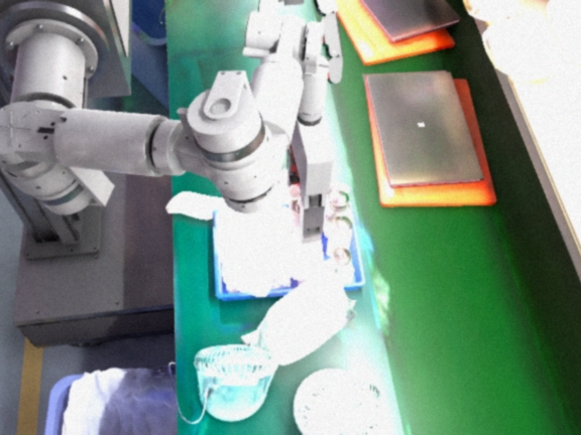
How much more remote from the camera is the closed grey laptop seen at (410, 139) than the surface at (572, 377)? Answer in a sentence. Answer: From the viewpoint, the closed grey laptop seen at (410, 139) is farther than the surface at (572, 377) by approximately 27 centimeters.
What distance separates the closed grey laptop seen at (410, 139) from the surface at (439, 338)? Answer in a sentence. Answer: A straight line from the closed grey laptop seen at (410, 139) to the surface at (439, 338) would be 49 centimeters long.
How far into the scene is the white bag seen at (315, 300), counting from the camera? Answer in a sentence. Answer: The white bag seen at (315, 300) sits 110 centimeters from the camera.
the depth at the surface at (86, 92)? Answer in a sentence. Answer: The surface at (86, 92) appears at a camera distance of 100 centimeters.
